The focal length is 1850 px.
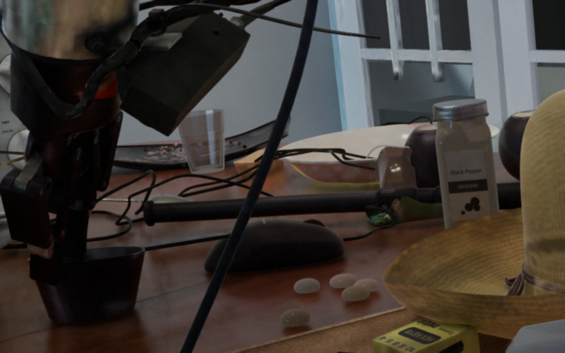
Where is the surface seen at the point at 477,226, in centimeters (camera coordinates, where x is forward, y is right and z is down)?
(130.8, 13.8, 3.5)

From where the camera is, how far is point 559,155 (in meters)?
1.122

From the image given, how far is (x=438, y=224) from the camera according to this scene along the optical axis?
5.032ft

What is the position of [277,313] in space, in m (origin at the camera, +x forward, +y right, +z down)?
(1.279, -0.004, 0.094)

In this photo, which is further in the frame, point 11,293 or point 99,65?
point 11,293

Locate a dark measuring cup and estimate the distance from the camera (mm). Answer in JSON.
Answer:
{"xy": [118, 274], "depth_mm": 1304}

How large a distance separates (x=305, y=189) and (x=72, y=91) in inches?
24.43

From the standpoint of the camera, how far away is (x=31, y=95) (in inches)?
47.08

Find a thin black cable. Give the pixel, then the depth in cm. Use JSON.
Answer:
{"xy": [119, 187], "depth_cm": 158.0}

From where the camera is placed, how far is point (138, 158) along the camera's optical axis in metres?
2.043

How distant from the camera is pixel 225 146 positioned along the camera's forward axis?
204.3 cm

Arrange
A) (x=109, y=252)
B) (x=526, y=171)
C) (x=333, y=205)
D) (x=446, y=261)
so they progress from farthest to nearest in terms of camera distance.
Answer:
(x=333, y=205), (x=109, y=252), (x=446, y=261), (x=526, y=171)

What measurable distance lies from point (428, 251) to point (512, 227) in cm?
9.0

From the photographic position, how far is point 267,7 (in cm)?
129.8

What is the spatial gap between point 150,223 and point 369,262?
0.884 feet

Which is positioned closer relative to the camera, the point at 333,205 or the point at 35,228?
the point at 35,228

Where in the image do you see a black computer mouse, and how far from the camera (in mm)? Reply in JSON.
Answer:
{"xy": [264, 241], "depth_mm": 1417}

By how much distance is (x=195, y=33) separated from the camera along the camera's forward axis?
1217mm

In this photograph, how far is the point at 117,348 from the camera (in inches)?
48.23

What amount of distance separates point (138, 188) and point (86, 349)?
2.213ft
